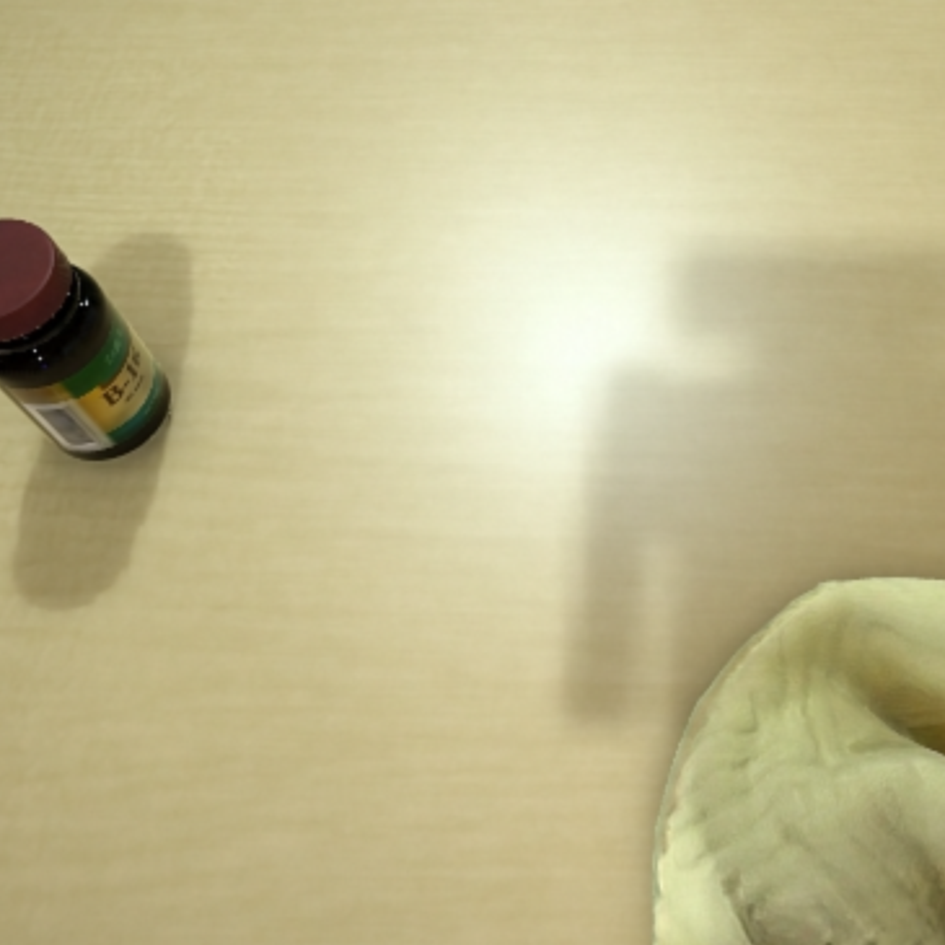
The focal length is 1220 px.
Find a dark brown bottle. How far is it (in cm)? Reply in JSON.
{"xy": [97, 368], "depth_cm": 41.4}
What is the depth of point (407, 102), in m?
0.540
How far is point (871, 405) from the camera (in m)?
0.464
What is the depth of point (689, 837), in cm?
38.0
